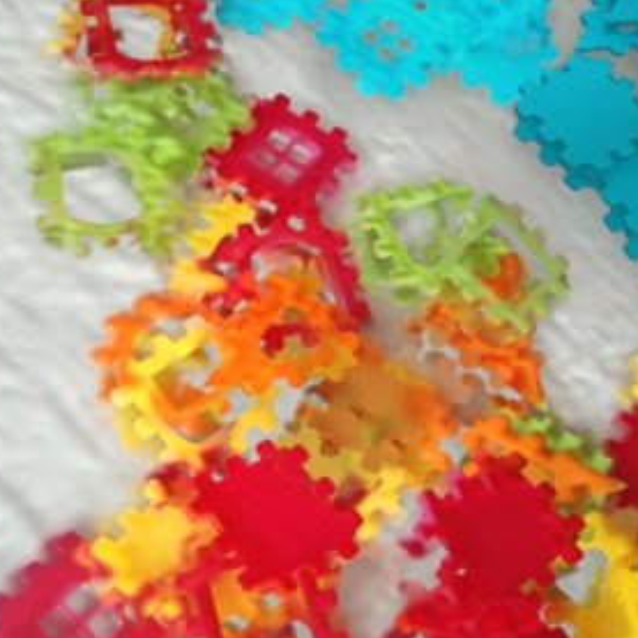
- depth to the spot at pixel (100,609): 29 centimeters.
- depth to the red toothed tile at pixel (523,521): 32 centimeters.
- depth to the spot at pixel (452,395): 35 centimeters.
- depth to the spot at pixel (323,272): 37 centimeters.
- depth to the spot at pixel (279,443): 33 centimeters.
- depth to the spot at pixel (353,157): 40 centimeters.
